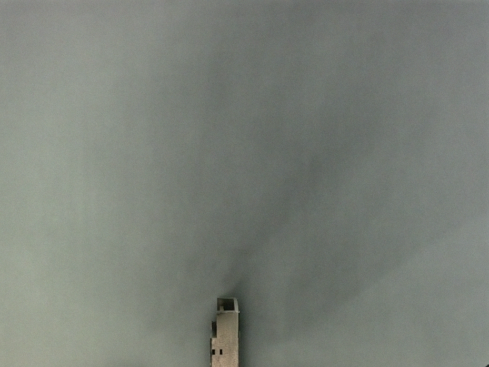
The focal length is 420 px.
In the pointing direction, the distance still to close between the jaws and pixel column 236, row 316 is 0.015 m.
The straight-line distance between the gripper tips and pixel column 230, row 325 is 0.014 m.
